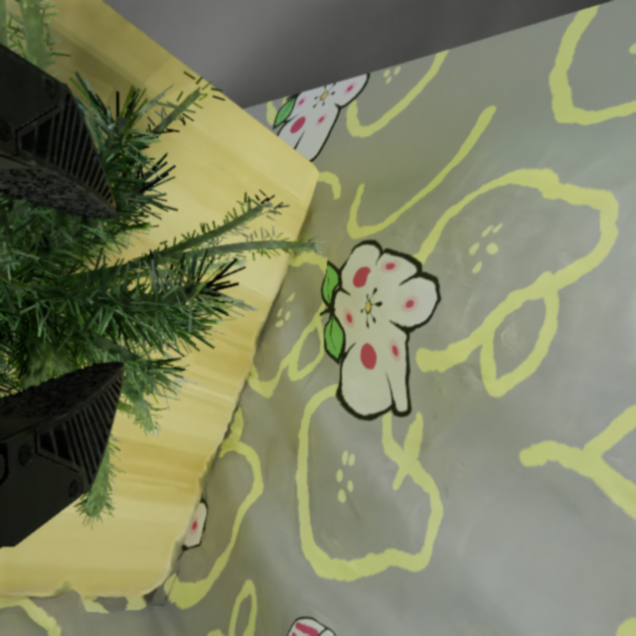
(1) How far away from the viewer does the small green artificial tree at x=31, y=341 sit? I need it in meters.
Solution: Roughly 0.26m.
(2) Tell me the distance between the camera and the point at x=198, y=37. I need it in meters.
Solution: Roughly 1.36m from the viewpoint.
(3) Please tell me the depth of the point at x=49, y=397 as seen from the camera. I need it in meters.
Solution: 0.16m or so.
(4) Which is farther from the spot the photo was taken from, the point at x=205, y=303 or the point at x=311, y=9?
Solution: That's the point at x=311, y=9.
(5) Depth reading at the point at x=260, y=52? I need it in meters.
Solution: It's 1.49m away.
(6) Give me the depth of the point at x=217, y=24. I need it in meters.
Solution: Roughly 1.39m.
